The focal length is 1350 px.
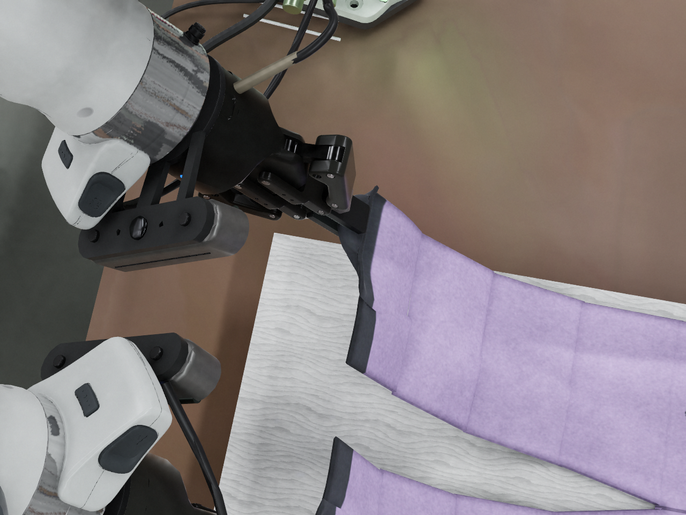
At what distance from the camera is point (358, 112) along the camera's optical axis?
126.6 cm

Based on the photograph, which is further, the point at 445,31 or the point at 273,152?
the point at 445,31

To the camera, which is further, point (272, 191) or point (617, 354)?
point (617, 354)

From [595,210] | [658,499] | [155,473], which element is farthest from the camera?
[595,210]

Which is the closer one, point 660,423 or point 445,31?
point 660,423

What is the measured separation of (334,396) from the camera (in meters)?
1.079

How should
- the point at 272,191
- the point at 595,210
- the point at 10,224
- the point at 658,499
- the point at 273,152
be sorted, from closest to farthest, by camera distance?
the point at 273,152
the point at 272,191
the point at 658,499
the point at 595,210
the point at 10,224

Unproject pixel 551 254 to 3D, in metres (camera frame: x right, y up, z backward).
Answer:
(0.188, 0.003, -1.217)

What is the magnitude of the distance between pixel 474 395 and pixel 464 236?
8.49 inches

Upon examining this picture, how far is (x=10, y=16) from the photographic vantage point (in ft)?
2.304

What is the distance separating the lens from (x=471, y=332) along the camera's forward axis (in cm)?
105.0

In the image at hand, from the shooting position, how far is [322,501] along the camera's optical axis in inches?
34.79

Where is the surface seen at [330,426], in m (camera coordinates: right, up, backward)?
(-0.010, -0.134, -1.070)

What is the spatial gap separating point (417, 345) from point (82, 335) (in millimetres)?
1028

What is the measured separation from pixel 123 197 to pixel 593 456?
445 mm

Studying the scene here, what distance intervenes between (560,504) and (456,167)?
0.345 meters

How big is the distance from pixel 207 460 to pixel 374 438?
0.347m

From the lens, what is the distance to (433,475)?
105.7 centimetres

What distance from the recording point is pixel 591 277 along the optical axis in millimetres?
1210

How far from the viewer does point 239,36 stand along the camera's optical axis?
129.4cm

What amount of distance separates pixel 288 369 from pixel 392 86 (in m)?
0.328

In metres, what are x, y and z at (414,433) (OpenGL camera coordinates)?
(0.057, -0.140, -1.069)

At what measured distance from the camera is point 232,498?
105.0 cm
